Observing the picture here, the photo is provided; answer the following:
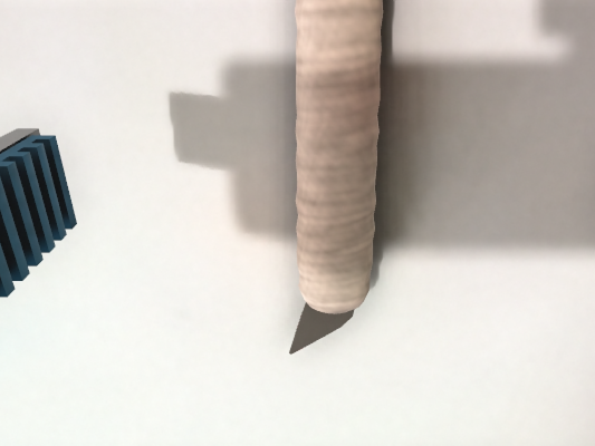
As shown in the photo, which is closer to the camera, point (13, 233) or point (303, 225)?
point (13, 233)

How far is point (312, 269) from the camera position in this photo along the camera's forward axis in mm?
125

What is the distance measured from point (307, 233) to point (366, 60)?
0.041 metres

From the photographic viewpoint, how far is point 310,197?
11.7cm

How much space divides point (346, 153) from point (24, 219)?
0.062 metres

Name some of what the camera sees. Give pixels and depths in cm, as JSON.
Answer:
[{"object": "wrapped trimming knife", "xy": [351, 69], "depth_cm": 10.2}]

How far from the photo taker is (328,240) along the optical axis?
12.0 cm

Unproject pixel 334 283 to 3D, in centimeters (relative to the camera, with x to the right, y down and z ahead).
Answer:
(0.9, 1.5, 12.6)

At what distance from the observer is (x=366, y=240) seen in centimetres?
12.2

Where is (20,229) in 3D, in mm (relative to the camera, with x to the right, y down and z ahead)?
(-40, 1, 77)

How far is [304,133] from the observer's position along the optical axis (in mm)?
111

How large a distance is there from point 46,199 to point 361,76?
6.1 cm

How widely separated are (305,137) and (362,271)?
0.036 metres

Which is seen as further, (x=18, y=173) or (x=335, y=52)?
(x=335, y=52)

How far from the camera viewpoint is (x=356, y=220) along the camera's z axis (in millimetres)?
118

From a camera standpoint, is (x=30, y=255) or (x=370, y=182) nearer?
(x=30, y=255)

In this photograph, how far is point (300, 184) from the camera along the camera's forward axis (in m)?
0.118

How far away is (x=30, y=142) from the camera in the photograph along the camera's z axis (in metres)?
0.082
